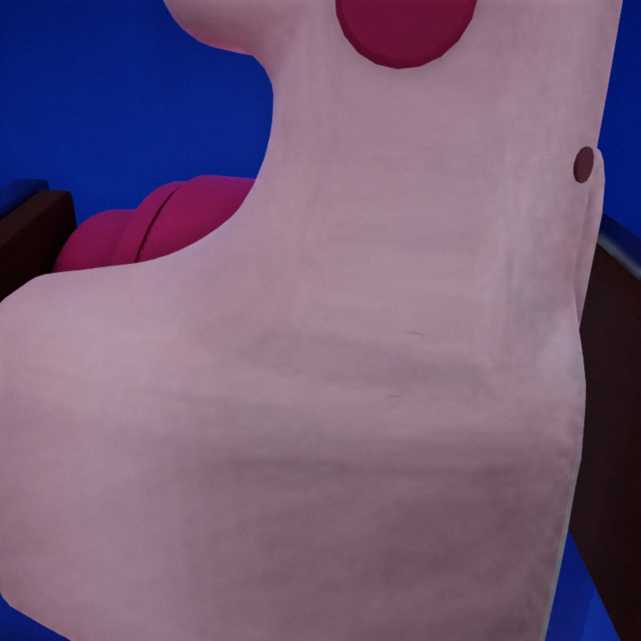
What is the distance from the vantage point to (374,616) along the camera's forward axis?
0.033 metres

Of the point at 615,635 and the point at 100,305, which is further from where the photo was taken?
the point at 615,635

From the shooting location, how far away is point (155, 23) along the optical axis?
3.78 inches

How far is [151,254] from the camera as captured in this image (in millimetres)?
58

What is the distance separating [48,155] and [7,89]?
0.011 meters

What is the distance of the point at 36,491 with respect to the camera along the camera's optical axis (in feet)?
0.126

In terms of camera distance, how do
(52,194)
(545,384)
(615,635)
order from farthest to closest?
(615,635) → (52,194) → (545,384)

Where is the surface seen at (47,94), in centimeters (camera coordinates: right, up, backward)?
(-4.3, 3.5, -9.9)

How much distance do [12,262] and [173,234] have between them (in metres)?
0.015

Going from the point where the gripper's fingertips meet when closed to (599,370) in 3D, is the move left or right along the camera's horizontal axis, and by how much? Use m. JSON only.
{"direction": "right", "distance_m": 0.026}

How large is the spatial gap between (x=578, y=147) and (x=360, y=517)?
0.023m

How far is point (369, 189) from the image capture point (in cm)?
3.5

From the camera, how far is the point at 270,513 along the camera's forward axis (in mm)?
33

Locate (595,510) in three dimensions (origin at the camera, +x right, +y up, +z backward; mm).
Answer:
(23, -16, -54)

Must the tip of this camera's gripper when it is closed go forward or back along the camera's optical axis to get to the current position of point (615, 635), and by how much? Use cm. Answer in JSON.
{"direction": "forward", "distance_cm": 2.4}

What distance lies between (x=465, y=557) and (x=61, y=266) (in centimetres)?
5.0

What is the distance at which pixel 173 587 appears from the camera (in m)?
0.036

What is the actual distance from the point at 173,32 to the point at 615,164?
0.223ft

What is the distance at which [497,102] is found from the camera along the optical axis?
0.033m

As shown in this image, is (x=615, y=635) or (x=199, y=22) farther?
(x=615, y=635)

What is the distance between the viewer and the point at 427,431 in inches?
1.21

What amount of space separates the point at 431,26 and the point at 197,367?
22 mm

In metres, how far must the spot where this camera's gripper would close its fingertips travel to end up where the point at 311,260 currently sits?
0.042

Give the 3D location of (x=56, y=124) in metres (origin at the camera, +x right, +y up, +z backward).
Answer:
(-0.042, 0.031, -0.100)

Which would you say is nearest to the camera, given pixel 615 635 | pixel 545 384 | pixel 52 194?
pixel 545 384

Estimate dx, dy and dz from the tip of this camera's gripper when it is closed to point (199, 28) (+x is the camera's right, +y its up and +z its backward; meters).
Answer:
(-0.005, 0.014, 0.038)
